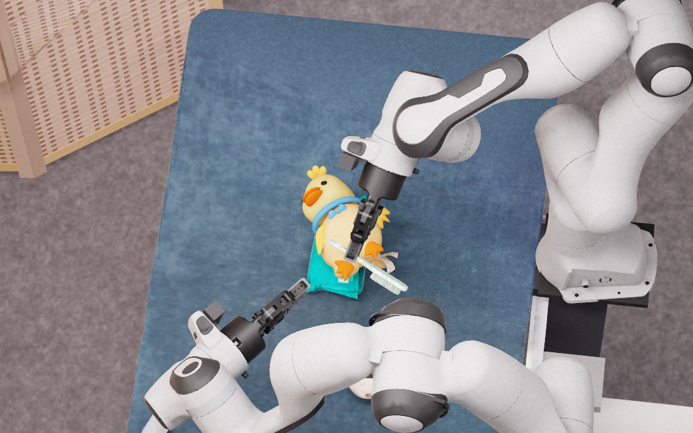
Compute the depth of the surface at column 628, row 172 in camera coordinates. In meters, please.
4.37 metres
Say which is more distant from the camera: the surface at column 606, row 207 or the surface at column 656, row 425.
the surface at column 656, row 425
What's the range from the camera to the light green brush at pixel column 386, row 282? In meters, please.
4.42 metres
In this picture, how far from the camera is the surface at column 496, row 391? In meters, please.
4.02 metres
Please tell me the depth of the surface at column 435, row 111 as seen from the camera. In meters, please.
4.23 metres
So how far away from us is the surface at column 544, row 148 in this picture? In meters, please.
4.46 metres
